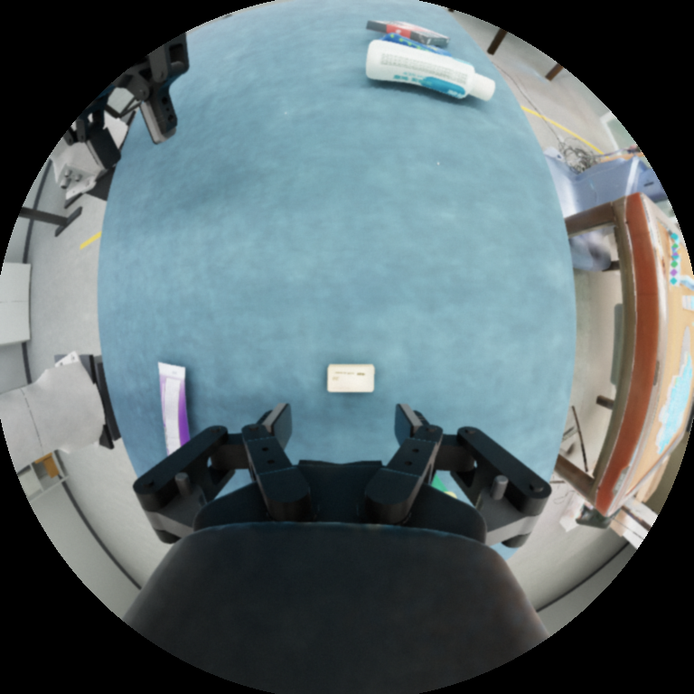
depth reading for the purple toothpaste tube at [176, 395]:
22.6 cm
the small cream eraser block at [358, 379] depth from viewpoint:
22.6 cm
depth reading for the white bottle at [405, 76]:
16.3 cm
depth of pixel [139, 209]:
21.7 cm
